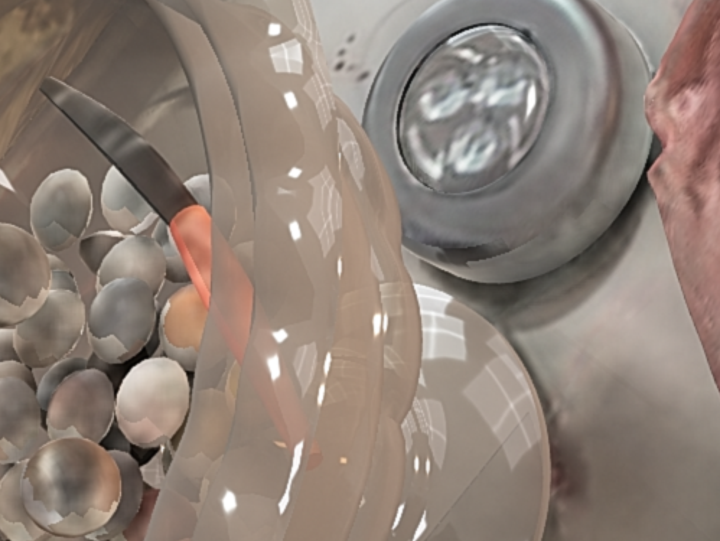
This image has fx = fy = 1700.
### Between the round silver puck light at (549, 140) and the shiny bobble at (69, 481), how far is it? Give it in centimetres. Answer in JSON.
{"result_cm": 14.1}

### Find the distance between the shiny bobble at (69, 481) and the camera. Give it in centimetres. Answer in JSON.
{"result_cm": 28.5}

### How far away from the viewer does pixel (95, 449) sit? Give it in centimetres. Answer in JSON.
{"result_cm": 29.1}

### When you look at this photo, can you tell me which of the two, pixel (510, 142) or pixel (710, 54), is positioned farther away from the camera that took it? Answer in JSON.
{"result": "pixel (510, 142)"}

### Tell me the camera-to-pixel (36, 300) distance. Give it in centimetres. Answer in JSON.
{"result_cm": 31.5}

